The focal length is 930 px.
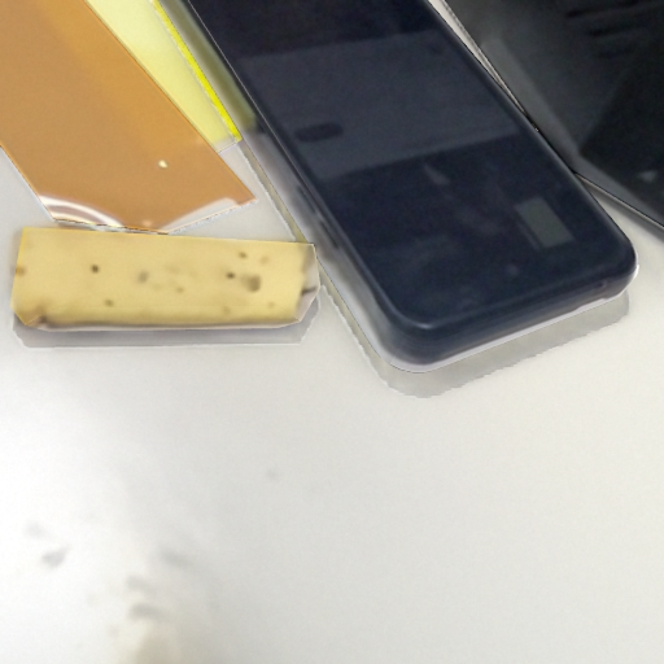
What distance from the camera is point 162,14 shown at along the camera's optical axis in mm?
275

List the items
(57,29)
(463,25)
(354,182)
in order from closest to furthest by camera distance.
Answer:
(354,182) < (57,29) < (463,25)

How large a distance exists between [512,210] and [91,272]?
4.38 inches

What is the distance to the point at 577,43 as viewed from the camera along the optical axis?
0.264 meters

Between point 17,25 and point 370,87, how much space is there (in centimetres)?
9.9

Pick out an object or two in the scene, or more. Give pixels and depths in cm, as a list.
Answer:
- black phone (383,123): 25.3 cm
- pale yellow block (213,295): 20.8 cm

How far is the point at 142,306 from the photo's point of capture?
20.3 cm

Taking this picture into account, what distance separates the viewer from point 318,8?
27.6 cm

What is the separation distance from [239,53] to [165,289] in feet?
0.278

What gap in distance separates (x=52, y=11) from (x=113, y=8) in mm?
18

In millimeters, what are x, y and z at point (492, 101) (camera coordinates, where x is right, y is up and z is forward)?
(47, 67, 271)

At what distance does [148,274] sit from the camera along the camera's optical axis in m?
0.206

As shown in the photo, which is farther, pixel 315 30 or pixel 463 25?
pixel 463 25

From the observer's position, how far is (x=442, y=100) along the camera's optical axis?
0.871 feet

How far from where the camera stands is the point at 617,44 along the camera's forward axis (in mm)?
251

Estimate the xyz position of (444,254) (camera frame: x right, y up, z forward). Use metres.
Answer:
(0.028, 0.019, 0.230)

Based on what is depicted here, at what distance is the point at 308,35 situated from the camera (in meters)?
0.267

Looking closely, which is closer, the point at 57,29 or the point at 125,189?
the point at 125,189
